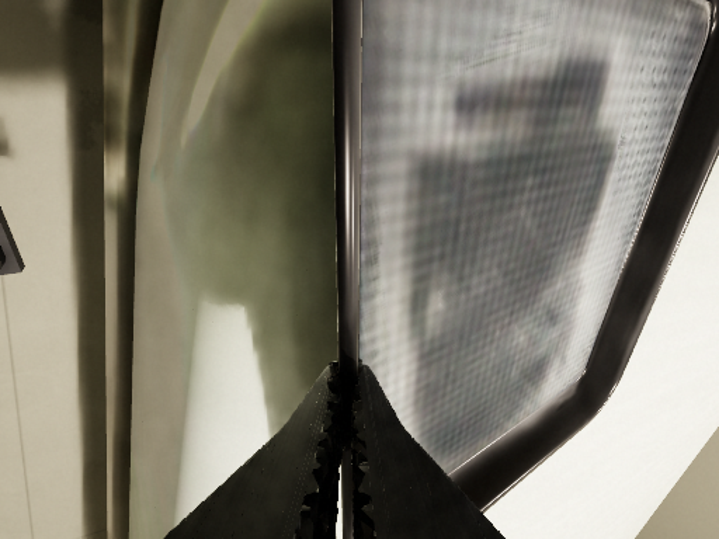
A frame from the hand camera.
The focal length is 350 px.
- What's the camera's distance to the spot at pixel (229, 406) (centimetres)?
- About 15.2cm.
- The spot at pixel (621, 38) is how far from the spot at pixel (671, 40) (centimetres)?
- About 4.1cm.
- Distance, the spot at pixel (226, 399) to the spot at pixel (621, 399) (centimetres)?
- About 49.0cm.
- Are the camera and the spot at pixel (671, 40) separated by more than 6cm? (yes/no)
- Yes.
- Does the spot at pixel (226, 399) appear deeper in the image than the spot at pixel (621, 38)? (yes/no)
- Yes.
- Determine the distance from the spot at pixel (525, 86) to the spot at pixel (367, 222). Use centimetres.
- About 6.5cm.
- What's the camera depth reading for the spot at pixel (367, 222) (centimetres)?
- About 9.1cm.
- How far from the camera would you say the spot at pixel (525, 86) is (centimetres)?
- About 10.4cm.
